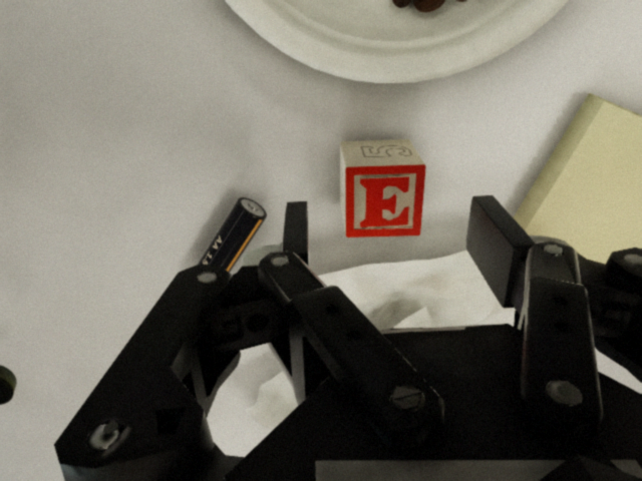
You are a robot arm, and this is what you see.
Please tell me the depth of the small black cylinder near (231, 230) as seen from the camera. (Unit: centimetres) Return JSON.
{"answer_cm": 20.3}
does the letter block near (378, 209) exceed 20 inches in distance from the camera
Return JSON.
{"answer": false}
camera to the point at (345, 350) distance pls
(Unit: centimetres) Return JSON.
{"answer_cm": 8.8}
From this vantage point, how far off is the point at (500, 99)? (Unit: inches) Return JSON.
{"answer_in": 7.7}
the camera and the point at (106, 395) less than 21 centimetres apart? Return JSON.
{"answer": true}
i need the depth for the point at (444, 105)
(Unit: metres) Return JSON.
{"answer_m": 0.195}
